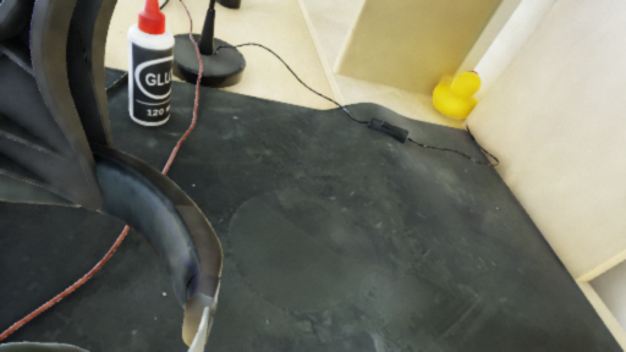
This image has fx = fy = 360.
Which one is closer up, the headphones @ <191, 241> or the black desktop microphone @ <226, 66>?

The headphones is nearer.

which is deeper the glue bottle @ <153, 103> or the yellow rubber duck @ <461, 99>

That's the yellow rubber duck.

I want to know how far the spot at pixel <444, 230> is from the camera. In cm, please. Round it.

That's 41 cm.

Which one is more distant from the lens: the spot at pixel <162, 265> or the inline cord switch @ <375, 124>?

That's the inline cord switch @ <375, 124>.

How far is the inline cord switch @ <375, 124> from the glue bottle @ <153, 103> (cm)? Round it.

Estimated: 28 cm.

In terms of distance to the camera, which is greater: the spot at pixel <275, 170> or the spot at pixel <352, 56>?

It's the spot at pixel <352, 56>.

